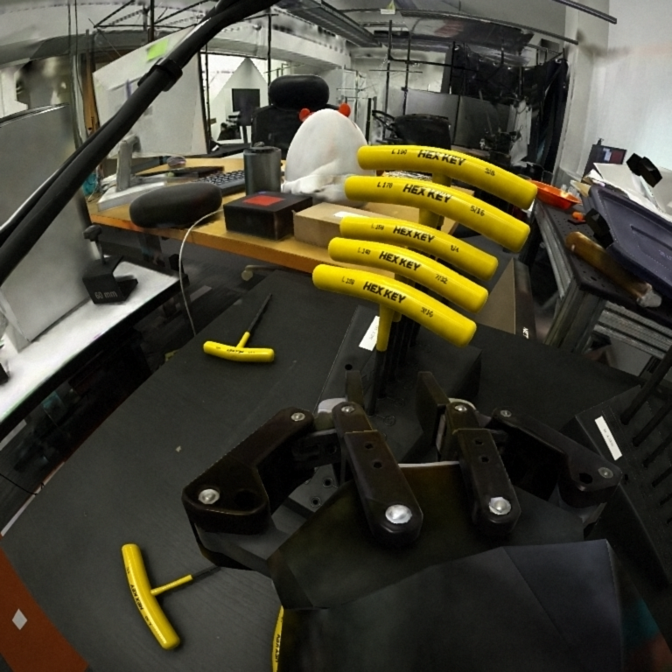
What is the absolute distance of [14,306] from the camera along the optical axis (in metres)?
0.40

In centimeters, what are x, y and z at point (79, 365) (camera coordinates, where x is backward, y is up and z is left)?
(-44.6, -5.1, 44.5)

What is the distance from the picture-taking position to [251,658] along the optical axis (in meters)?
0.12

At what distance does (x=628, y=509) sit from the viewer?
0.16 m

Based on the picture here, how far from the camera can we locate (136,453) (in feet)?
0.77

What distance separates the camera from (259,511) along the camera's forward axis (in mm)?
70

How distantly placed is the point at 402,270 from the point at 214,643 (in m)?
0.26

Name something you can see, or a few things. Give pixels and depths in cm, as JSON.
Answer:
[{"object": "largest yellow wrench", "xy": [509, 183], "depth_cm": 16.9}, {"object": "black box", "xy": [284, 223], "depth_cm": 51.3}]

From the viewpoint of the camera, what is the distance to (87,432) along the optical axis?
3.333ft

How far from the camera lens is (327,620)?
3.6cm

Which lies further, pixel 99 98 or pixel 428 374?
pixel 99 98

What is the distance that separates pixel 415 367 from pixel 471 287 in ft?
0.40

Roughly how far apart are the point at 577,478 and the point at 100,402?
5.074 ft

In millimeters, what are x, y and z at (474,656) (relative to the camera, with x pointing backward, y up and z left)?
(-22, -36, -16)

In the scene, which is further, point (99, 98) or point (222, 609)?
point (99, 98)

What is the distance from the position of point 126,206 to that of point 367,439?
0.97 m

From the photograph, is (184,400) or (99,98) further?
(99,98)

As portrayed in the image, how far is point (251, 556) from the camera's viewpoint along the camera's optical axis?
0.07m
